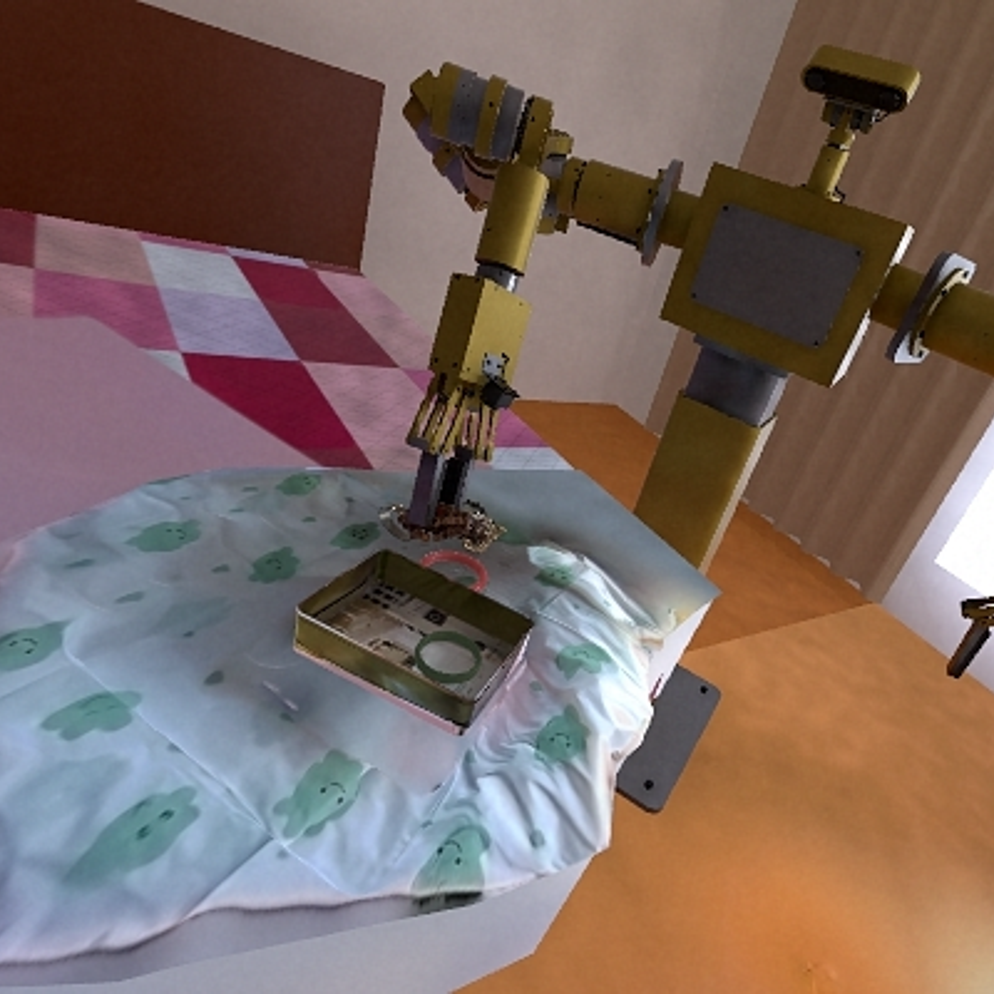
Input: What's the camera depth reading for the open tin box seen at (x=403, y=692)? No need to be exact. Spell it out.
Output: sixty-four centimetres
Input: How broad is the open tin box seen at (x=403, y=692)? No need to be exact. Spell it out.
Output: twenty-one centimetres
